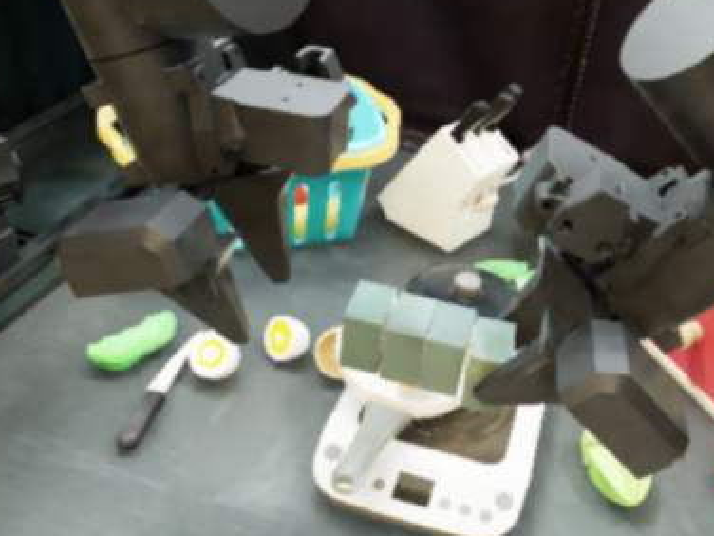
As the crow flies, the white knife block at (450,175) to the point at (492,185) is 65 millimeters.
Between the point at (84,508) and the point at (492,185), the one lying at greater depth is the point at (492,185).
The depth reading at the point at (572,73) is 854 millimeters.
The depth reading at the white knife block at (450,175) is 744 millimeters.
